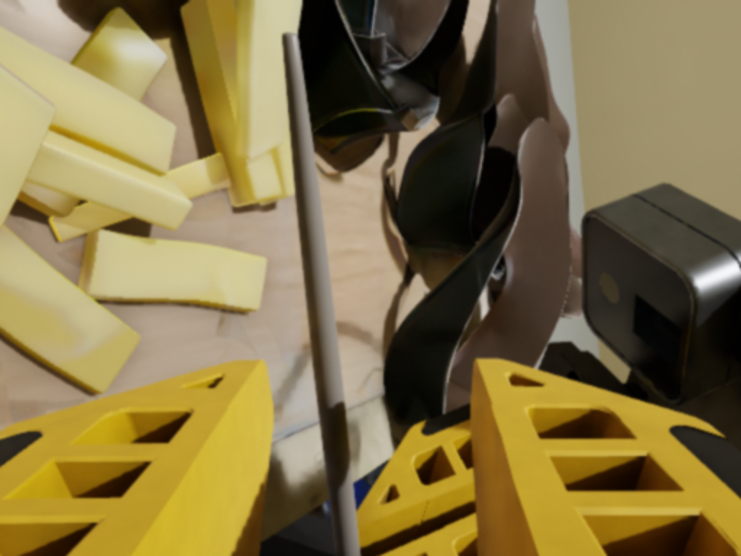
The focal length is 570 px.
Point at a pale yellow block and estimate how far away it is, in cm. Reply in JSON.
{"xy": [28, 317], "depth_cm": 21.6}
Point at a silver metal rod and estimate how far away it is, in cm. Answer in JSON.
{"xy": [317, 248], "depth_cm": 9.1}
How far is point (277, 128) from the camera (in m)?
0.282
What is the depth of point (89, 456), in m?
0.061
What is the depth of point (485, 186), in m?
0.457
